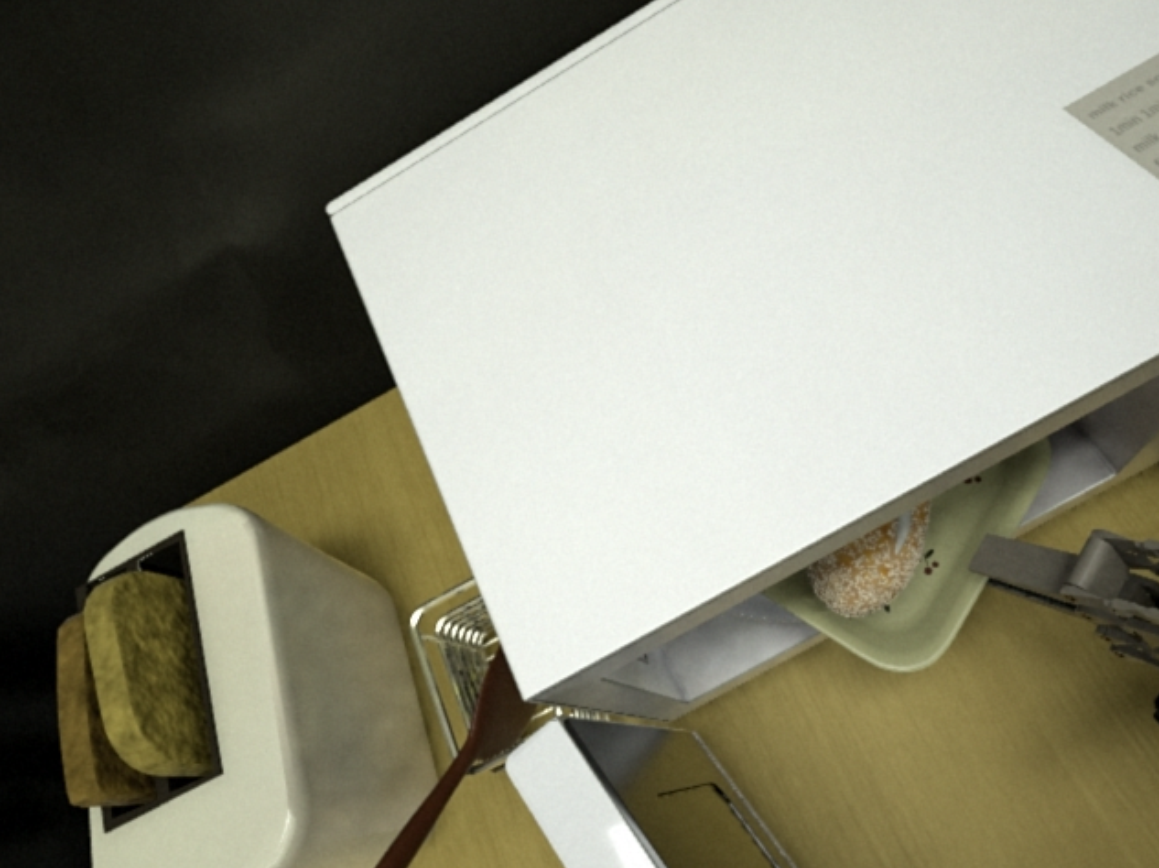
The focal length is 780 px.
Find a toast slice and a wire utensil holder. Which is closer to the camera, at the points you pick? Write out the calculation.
Toast slice: at (121, 608), depth ~ 39.7 cm
Wire utensil holder: at (464, 674), depth ~ 50.6 cm
Compare the depths: 39.7 < 50.6
Answer: toast slice
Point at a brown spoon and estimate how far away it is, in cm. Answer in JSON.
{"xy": [493, 731], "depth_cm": 45.2}
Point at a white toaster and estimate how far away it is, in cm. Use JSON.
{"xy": [319, 790], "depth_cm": 40.7}
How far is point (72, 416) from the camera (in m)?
0.536
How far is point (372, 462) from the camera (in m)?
0.627
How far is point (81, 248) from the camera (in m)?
0.440
